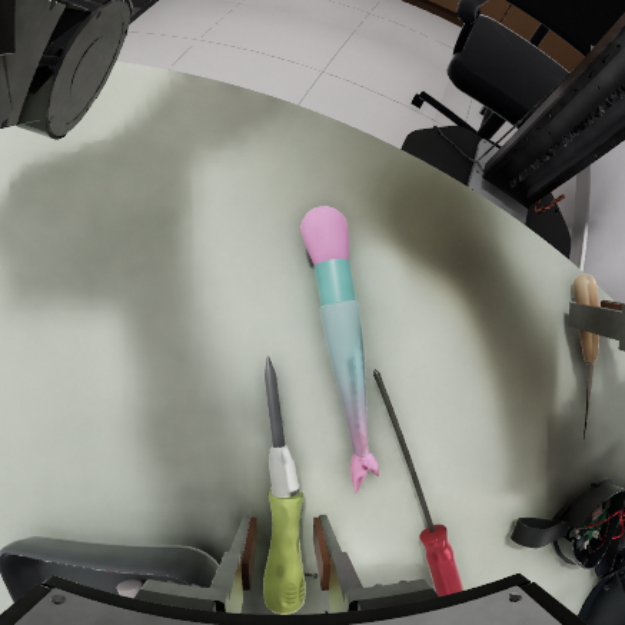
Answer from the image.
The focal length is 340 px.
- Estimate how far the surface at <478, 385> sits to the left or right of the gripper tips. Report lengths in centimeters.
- My estimate is 11.2 centimeters to the right.
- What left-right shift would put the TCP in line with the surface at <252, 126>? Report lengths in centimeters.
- Best guess: 2.1 centimeters to the left.
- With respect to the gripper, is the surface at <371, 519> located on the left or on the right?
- The answer is right.
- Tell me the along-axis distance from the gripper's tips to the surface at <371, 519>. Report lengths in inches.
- 0.4 inches more.
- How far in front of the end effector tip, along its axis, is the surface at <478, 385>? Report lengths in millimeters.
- 10 millimeters or so.
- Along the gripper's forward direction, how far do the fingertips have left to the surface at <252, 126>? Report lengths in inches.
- Around 0.4 inches to go.
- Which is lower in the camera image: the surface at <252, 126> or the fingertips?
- In the camera image, the fingertips appear lower than the surface at <252, 126>.
